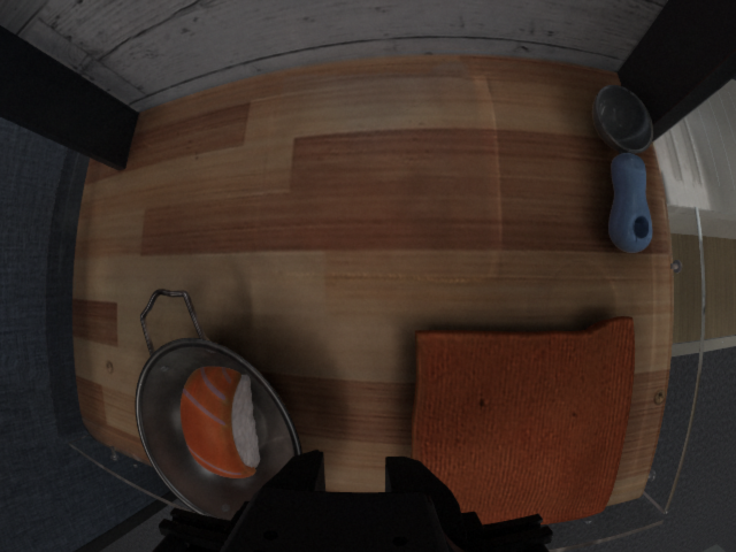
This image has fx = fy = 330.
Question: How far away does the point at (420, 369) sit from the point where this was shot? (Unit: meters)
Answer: Close to 0.129 m.

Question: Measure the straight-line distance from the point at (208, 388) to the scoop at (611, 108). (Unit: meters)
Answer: It comes to 0.239 m.

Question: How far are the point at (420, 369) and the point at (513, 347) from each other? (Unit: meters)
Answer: About 0.039 m.

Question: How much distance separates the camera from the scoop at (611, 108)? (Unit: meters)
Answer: Approximately 0.126 m.

